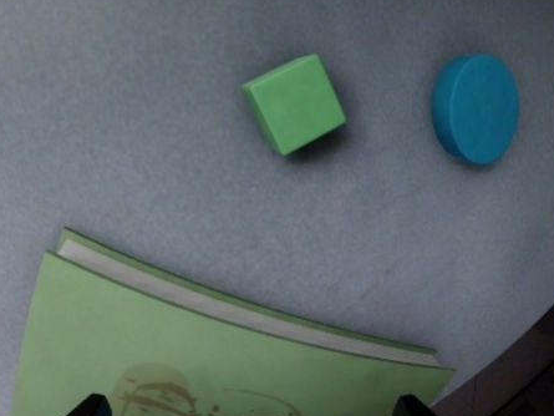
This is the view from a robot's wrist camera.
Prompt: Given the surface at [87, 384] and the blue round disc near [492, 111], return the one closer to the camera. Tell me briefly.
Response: Should be the surface at [87, 384].

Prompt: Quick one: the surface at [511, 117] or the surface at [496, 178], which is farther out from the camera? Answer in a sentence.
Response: It would be the surface at [496, 178].

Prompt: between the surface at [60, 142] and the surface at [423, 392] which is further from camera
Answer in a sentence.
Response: The surface at [423, 392] is farther.

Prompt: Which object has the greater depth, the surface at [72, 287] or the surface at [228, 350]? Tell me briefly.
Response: Farther: the surface at [228, 350]

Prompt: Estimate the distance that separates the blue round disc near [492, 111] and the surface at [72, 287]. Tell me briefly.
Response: Around 7.7in.

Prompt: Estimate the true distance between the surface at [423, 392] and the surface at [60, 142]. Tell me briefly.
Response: Around 9.2in, point to point.

